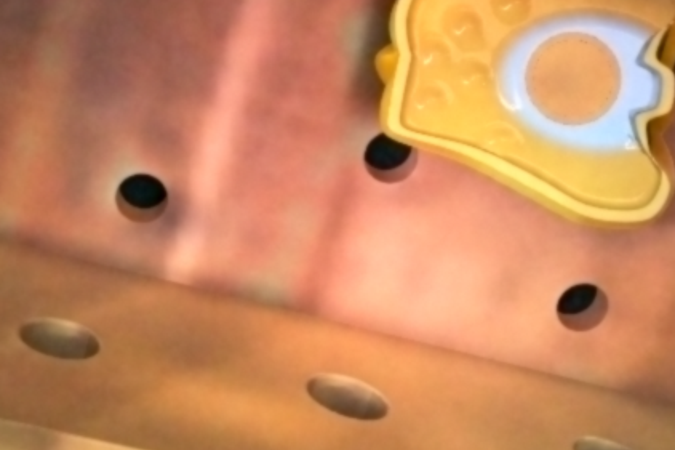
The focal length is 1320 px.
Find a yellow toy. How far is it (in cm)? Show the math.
Position in the image: (477, 69)
Endpoints: (390, 39), (671, 118)
Size in the image = sqrt((671 - 390)**2 + (118 - 39)**2) = 292 px
True size ~ 5.5 cm
Depth = focal length * true size / size in the image = 1320 * 5.5 / 292 = 24.9 cm
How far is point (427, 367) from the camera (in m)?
0.266
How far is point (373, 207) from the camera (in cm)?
26.8
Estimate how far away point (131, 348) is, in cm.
23.7
